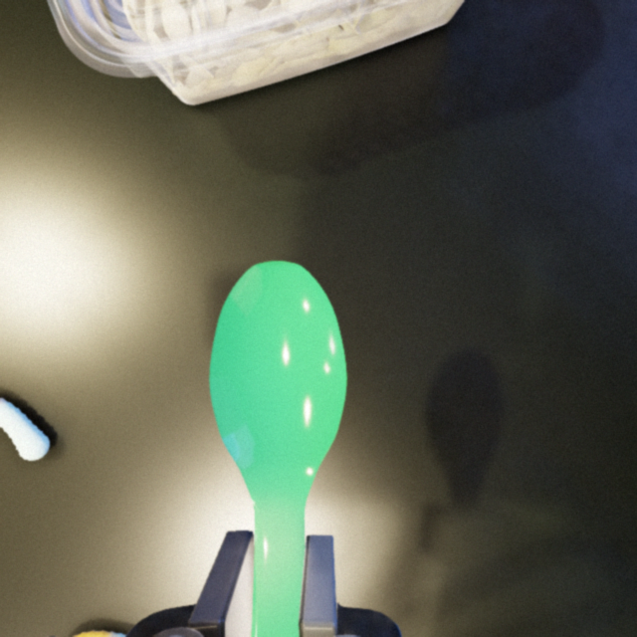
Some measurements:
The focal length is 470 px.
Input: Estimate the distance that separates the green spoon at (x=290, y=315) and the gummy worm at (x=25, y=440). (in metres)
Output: 0.157 m
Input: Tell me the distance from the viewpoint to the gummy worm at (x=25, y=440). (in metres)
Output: 0.206 m
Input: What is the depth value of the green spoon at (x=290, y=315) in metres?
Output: 0.121 m
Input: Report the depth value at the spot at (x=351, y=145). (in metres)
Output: 0.224 m
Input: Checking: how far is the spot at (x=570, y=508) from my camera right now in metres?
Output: 0.211 m
